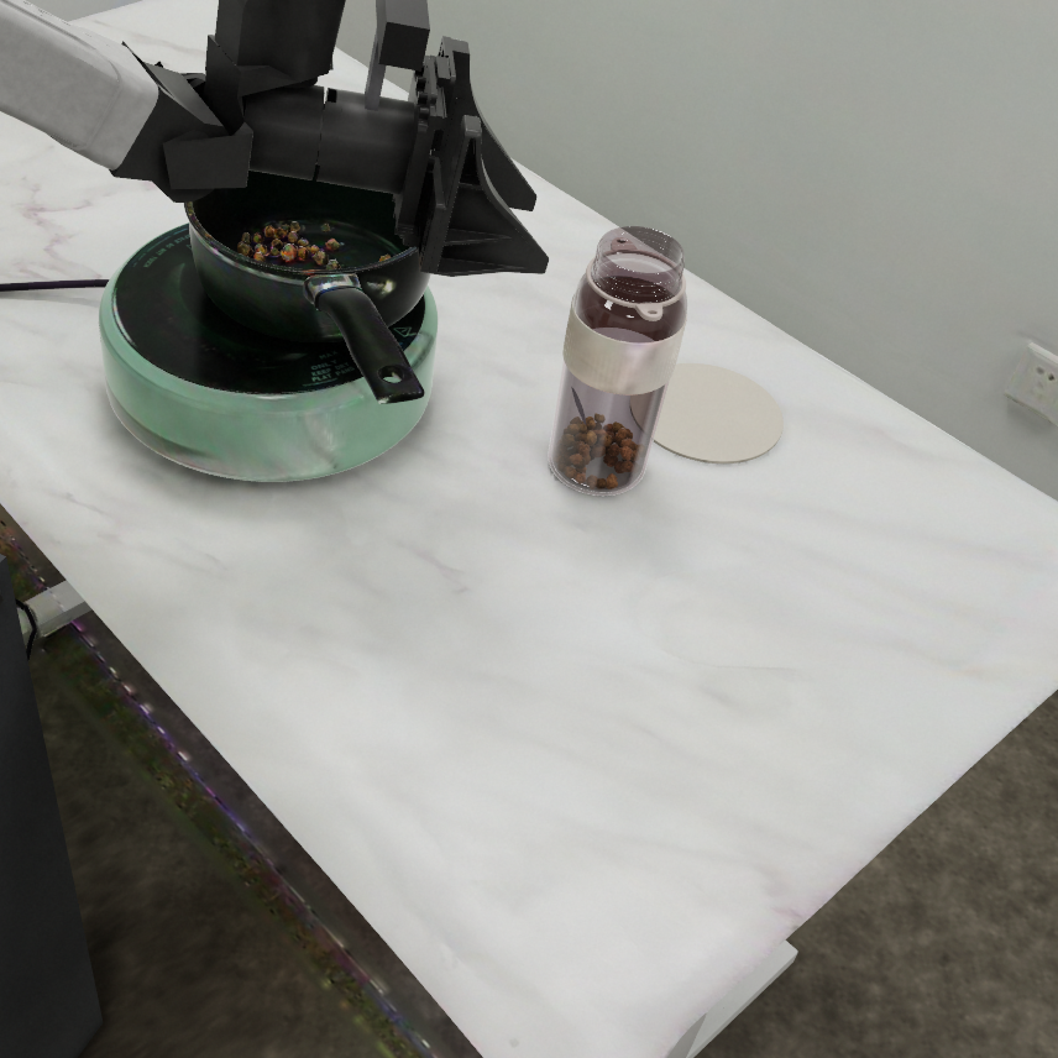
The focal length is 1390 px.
1. Figure out the length of the clear bottle.
A. 201 mm
B. 114 mm
C. 65 mm
D. 37 mm
A
2. To pick up the clear bottle, how wide is it across?
A. 81 mm
B. 124 mm
A
3. Now determine: the cream round coaster or the clear bottle, which is farther from the camera?
A. the clear bottle
B. the cream round coaster
B
